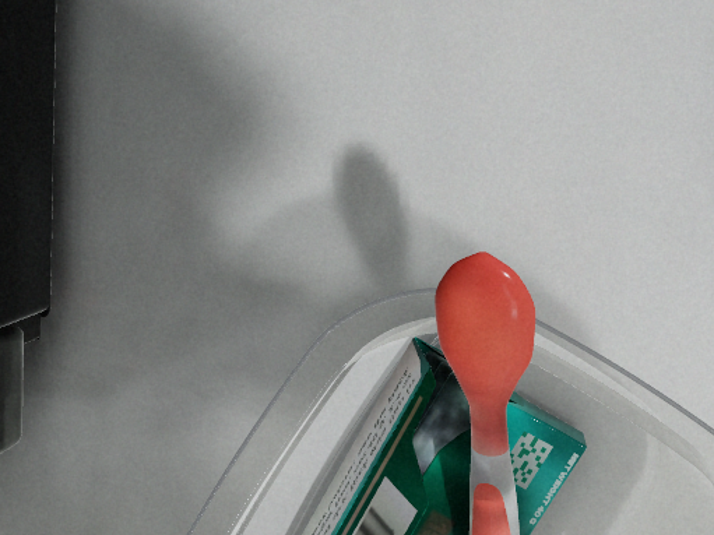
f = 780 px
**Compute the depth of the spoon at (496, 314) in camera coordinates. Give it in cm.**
Estimated at 15.0 cm.

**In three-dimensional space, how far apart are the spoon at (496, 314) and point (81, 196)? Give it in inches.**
Around 6.0 in, point to point.

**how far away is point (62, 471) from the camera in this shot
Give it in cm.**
It's about 27.2 cm away.

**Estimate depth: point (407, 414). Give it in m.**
About 0.207 m from the camera.

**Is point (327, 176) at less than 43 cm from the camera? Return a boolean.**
True

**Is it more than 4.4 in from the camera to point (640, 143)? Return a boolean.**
True

